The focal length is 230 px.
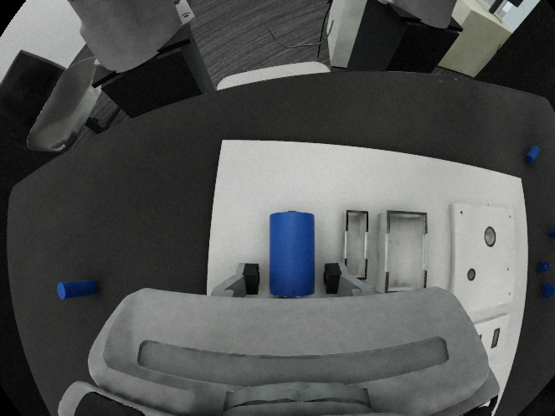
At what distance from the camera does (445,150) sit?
0.673 feet

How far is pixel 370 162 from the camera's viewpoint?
0.195 metres

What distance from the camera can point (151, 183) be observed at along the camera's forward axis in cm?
20.9

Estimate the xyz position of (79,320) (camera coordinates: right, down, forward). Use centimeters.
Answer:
(-24.2, 13.3, 18.2)

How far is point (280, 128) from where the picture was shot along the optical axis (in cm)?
21.4

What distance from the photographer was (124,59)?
0.734ft

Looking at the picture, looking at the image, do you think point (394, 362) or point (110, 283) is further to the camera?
point (110, 283)

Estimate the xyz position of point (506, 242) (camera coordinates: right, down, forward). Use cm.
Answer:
(25.6, 3.8, 16.4)

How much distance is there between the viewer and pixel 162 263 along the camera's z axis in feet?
0.634

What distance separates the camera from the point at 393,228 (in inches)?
7.17

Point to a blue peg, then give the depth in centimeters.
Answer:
(81, 288), 16.3 centimeters

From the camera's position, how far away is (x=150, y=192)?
0.207 metres

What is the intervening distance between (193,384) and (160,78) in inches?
14.67

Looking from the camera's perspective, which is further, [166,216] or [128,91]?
[128,91]

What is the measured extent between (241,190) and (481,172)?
26.7 centimetres

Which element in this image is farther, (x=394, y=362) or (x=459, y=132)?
(x=459, y=132)

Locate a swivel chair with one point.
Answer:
(58,84)

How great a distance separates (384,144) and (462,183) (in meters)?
0.098

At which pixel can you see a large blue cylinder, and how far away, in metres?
(287, 254), 0.150 metres

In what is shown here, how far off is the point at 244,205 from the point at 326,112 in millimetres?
124
